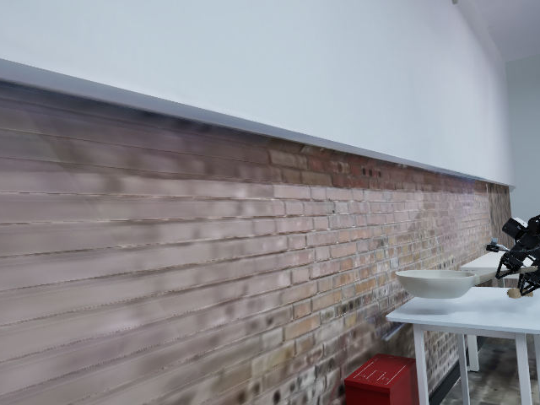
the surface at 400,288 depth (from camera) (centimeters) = 225.0
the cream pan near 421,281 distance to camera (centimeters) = 163.4
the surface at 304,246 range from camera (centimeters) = 152.1
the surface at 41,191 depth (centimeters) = 78.3
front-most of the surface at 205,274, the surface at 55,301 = surface at 55,301
